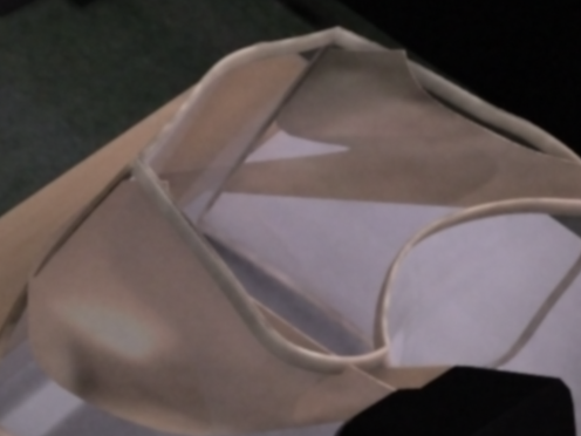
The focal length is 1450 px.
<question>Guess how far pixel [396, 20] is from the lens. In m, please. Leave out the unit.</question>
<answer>2.10</answer>
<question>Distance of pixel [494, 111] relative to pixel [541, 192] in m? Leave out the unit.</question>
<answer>0.05</answer>
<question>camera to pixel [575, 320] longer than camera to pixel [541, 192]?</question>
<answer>yes</answer>
